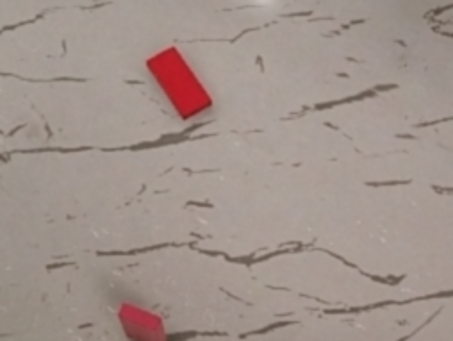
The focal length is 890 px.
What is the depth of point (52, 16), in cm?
54.0
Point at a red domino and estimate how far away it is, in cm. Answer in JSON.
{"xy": [164, 66], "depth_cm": 51.8}
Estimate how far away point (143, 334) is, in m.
0.424
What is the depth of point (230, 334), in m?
0.449
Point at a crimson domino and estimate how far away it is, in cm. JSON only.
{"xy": [134, 318], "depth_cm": 40.8}
